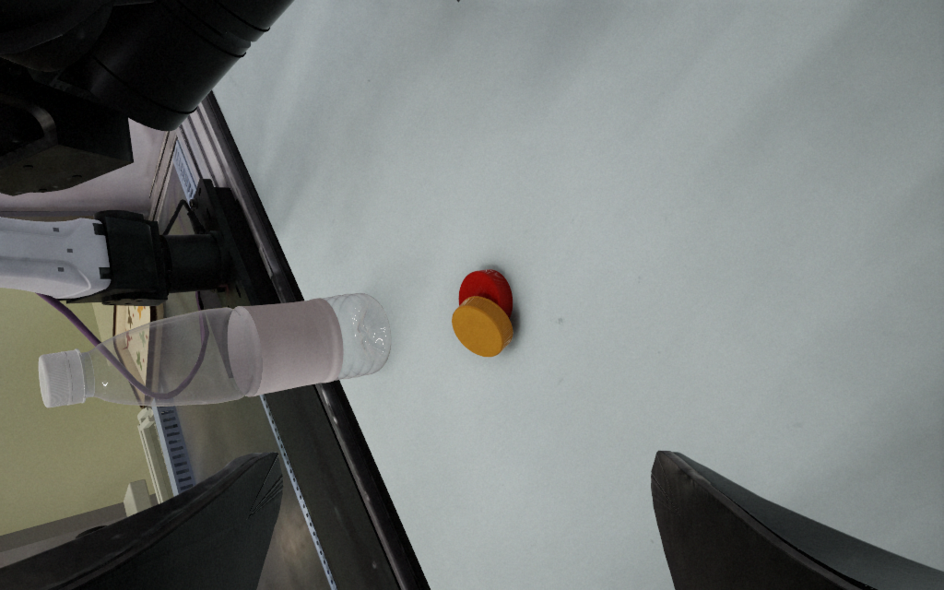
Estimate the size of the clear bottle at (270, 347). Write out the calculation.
Real span: about 20.3 cm
Edge pixels: (83, 374), (390, 331)
Apparent span = sqrt((390 - 83)^2 + (374 - 331)^2) = 310 px
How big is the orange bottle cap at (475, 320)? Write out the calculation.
Real span: about 3.8 cm
Edge pixels: (460, 305), (504, 348)
Apparent span = sqrt((504 - 460)^2 + (348 - 305)^2) = 62 px
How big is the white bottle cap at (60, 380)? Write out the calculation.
Real span: about 3.1 cm
Edge pixels: (57, 353), (64, 405)
Apparent span = sqrt((64 - 57)^2 + (405 - 353)^2) = 52 px
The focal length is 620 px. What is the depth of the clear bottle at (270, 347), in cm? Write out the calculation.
Distance from the camera = focal length * real span / apparent span = 620 * 20.3 / 310 = 40.6 cm
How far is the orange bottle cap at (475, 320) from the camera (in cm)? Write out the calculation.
Distance from the camera = focal length * real span / apparent span = 620 * 3.8 / 62 = 38.0 cm
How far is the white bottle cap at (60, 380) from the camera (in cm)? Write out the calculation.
Distance from the camera = focal length * real span / apparent span = 620 * 3.1 / 52 = 37.0 cm
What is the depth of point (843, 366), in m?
0.252
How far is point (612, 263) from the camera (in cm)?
33.2
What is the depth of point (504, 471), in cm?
40.9
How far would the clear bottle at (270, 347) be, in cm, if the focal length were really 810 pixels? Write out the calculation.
Distance from the camera = focal length * real span / apparent span = 810 * 20.3 / 310 = 53.0 cm
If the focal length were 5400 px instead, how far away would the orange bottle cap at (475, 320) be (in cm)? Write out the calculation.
Distance from the camera = focal length * real span / apparent span = 5400 * 3.8 / 62 = 331.0 cm
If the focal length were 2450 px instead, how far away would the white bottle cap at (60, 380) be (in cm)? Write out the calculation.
Distance from the camera = focal length * real span / apparent span = 2450 * 3.1 / 52 = 146.1 cm
